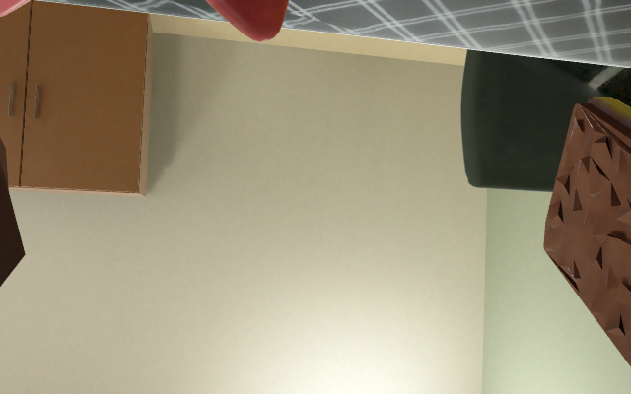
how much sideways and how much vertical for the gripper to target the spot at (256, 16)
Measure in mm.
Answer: 6 to the left and 20 up
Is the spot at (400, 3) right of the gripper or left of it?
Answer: right
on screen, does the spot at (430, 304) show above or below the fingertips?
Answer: below
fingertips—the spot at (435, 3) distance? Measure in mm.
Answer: 430
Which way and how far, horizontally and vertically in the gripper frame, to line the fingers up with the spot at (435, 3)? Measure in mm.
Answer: 119 to the right and 32 down
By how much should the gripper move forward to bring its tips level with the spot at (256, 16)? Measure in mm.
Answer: 34
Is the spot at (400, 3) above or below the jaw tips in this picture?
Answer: above
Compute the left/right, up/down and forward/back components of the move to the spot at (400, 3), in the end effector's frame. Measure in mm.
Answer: 91 to the right, 32 down and 416 forward
